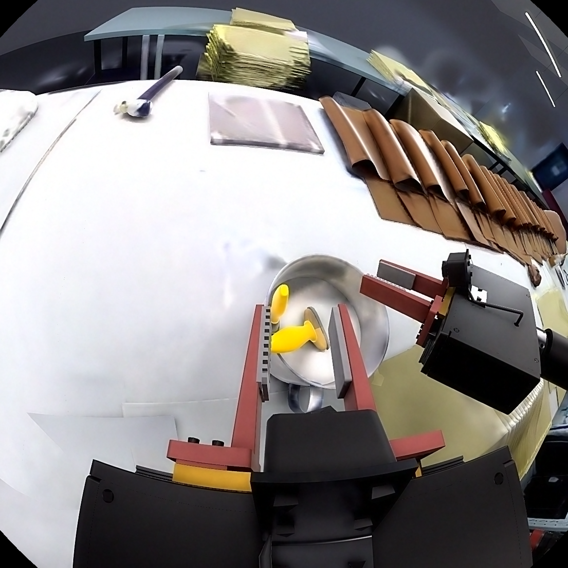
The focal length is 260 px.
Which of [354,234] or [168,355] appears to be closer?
[168,355]

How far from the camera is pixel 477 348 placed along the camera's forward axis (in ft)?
0.440

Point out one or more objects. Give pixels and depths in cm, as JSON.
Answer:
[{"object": "square plate", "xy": [242, 117], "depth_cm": 45.8}, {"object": "pale yellow sheet", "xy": [557, 299], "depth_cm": 88.0}, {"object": "yellow handled brush", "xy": [319, 338], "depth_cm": 27.2}]

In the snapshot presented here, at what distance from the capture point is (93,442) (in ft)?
0.627

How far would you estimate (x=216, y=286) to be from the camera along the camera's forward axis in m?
0.316

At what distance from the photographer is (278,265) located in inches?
14.10

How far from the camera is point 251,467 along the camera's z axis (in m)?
0.062

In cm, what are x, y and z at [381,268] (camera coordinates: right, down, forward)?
(10.2, -1.6, 25.7)

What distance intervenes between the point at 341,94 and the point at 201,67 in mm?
821

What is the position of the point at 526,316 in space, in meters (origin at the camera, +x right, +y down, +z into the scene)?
(0.211, 0.028, 0.155)

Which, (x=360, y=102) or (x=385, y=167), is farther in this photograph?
(x=360, y=102)

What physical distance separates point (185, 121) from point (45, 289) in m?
0.394

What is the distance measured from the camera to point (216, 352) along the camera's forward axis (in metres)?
0.285

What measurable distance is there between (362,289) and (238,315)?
153 millimetres

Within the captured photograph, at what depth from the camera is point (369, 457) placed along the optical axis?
0.117 feet

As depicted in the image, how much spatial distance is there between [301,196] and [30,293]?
443 millimetres

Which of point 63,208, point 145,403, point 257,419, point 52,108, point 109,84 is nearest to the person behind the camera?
point 257,419

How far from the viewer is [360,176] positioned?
20.40 inches
